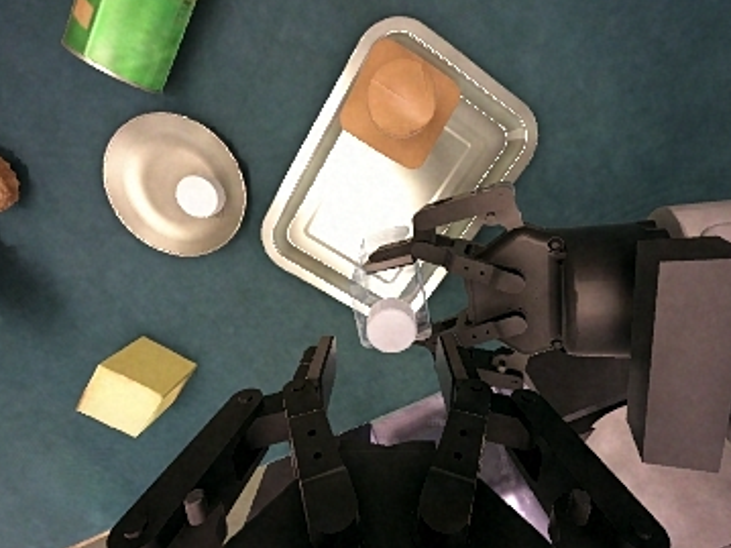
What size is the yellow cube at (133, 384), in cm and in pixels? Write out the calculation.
True size ≈ 8.8 cm
Endpoints: (98, 365), (169, 405)
Apparent size = sqrt((169 - 98)^2 + (405 - 365)^2) = 81 px
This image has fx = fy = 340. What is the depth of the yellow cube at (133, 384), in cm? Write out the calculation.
Distance = focal length * true size / apparent size = 340 * 8.8 / 81 = 36.9 cm
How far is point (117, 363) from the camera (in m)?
0.35
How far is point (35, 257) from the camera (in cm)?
36.4
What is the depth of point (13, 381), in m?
0.41
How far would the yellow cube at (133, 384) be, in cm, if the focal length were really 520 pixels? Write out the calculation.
Distance = focal length * true size / apparent size = 520 * 8.8 / 81 = 56.5 cm
